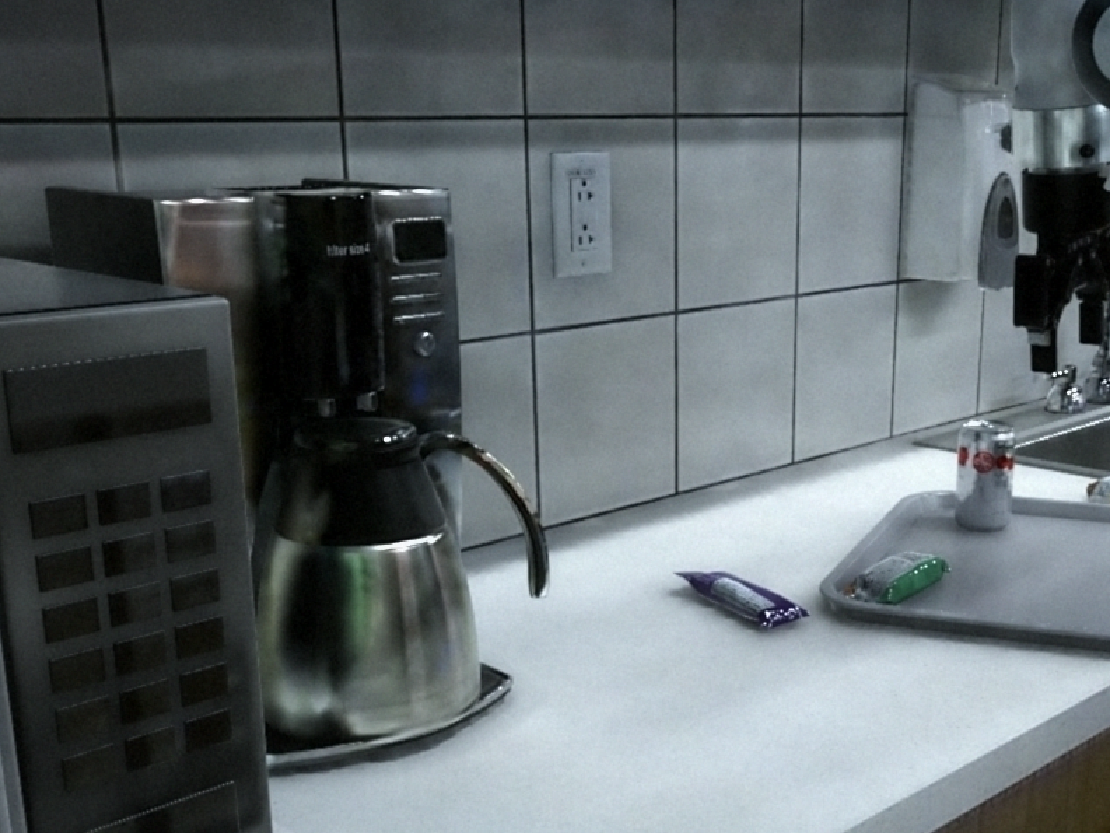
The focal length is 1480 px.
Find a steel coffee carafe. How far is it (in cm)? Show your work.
Location: (371, 654)
Edges: (397, 445), (407, 738)
Apparent size = sqrt((407 - 397)**2 + (738 - 445)**2) = 293 px
Actual size ~ 19.4 cm
Depth = focal length * actual size / apparent size = 1480 * 19.4 / 293 = 98.0 cm
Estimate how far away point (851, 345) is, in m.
1.825
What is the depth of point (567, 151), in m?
1.431
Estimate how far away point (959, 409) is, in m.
2.033
